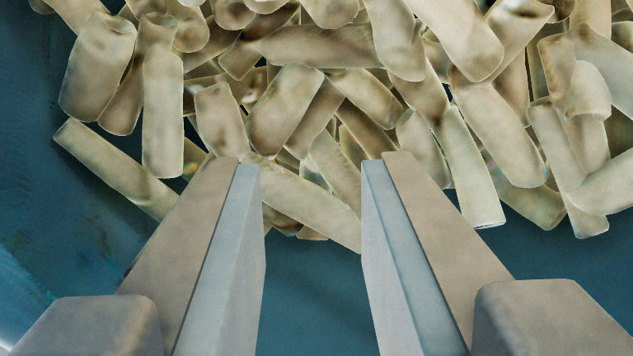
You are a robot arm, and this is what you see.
(1) Depth reading at the point at (290, 193)? Answer in a sentence.
Solution: The distance from the camera to the point at (290, 193) comes out to 15.9 cm.
(2) Depth of the rolled pastry @ (508, 128) from the viewer? Answer in a sentence.
Solution: By my estimate, the rolled pastry @ (508, 128) is 15.4 cm from the camera.
(3) Estimate the camera's range to the point at (565, 258). Answer in a sentence.
Solution: Measured from the camera, the point at (565, 258) is 16.8 cm away.
(4) For this image, determine the depth of the point at (161, 140). Answer in a sentence.
Solution: From the viewpoint of this photo, the point at (161, 140) is 16.4 cm away.
(5) What is the distance between the camera and the point at (135, 77)? Answer in a sentence.
Solution: Along the camera's viewing axis, the point at (135, 77) is 16.3 cm out.
